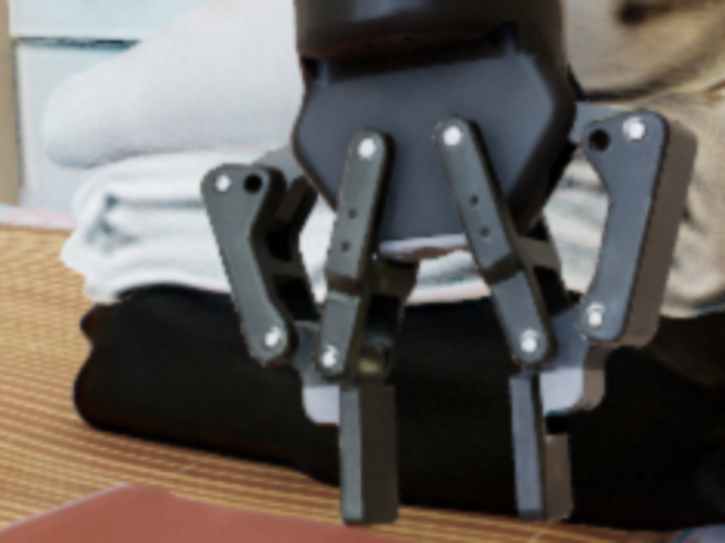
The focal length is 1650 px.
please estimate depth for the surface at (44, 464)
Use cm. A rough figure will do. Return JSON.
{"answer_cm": 69}
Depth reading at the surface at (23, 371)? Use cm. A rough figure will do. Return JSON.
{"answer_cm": 81}
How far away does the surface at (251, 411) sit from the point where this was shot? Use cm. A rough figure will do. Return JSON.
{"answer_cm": 69}
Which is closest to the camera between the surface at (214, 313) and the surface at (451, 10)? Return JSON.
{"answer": "surface at (451, 10)"}
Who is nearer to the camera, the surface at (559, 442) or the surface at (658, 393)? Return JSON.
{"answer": "surface at (559, 442)"}
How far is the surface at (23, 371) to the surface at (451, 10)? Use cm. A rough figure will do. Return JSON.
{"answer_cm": 45}
